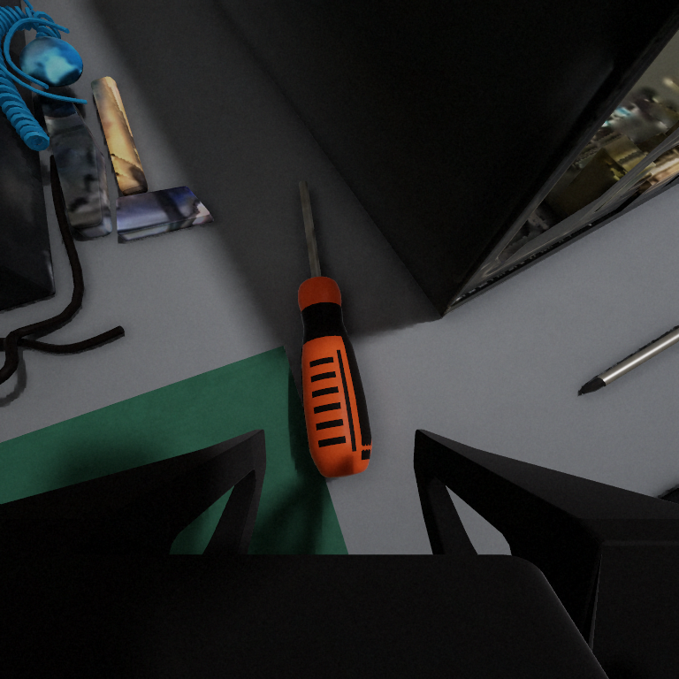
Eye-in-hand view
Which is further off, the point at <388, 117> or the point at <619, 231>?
The point at <619, 231>.

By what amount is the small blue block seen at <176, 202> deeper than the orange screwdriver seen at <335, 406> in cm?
6.2 centimeters.

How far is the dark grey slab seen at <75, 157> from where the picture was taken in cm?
22.4 centimeters.

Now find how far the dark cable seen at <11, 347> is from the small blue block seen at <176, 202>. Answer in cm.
11.9 centimeters.

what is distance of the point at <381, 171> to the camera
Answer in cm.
18.1 centimeters.

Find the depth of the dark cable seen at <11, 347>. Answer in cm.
17.3 centimeters.

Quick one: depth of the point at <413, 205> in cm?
17.0 centimeters.

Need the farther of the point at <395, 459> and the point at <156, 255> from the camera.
The point at <156, 255>.

